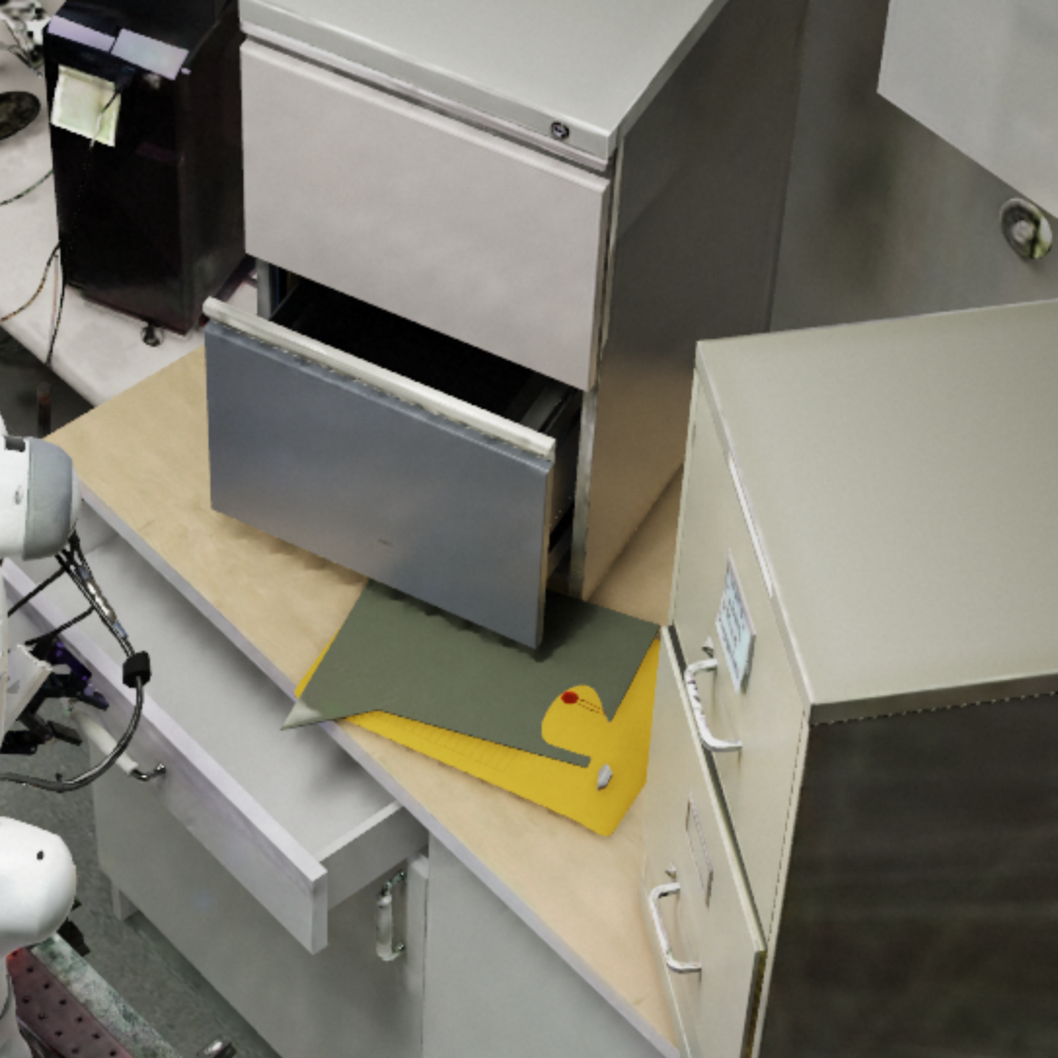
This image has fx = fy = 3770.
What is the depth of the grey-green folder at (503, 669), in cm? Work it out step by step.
Real span ≈ 30.6 cm
Edges: (328, 648), (629, 685)
Span in pixels = √((629 - 328)² + (685 - 648)²) = 303 px
Depth = focal length · real span / span in pixels = 3770 · 30.6 / 303 = 380.7 cm
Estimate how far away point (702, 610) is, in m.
3.16
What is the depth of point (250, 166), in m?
3.61
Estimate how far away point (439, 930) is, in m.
3.87
